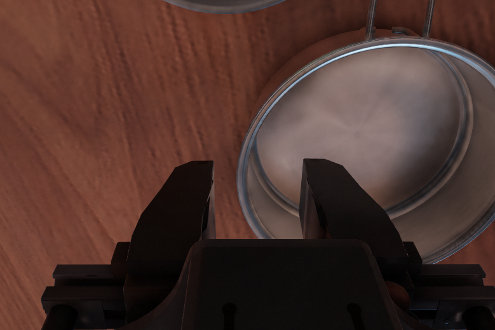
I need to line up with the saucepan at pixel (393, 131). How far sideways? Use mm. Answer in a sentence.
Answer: I'd say 56 mm right.
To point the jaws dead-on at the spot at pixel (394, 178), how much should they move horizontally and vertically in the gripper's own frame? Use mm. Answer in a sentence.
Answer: It's 59 mm right and 25 mm down in the gripper's frame.
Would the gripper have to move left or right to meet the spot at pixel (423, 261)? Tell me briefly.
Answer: The spot at pixel (423, 261)? right.
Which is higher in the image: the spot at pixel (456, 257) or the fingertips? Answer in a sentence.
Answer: The fingertips are higher in the image.
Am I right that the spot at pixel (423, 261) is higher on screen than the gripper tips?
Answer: No.
